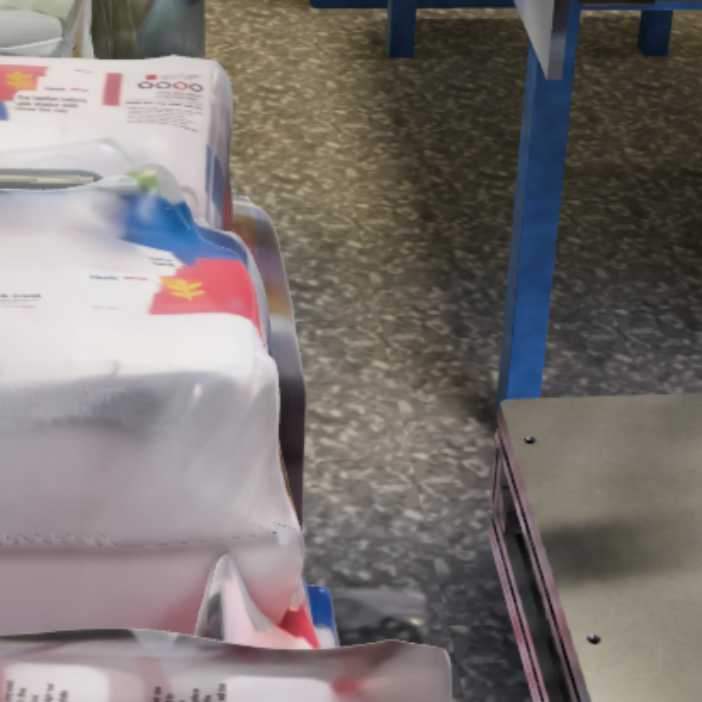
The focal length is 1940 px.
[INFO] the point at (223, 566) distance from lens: 1.57 m.
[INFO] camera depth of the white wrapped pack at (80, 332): 1.54 m.
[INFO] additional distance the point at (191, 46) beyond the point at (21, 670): 1.13 m.
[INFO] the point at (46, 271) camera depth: 1.61 m.
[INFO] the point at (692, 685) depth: 1.30 m.
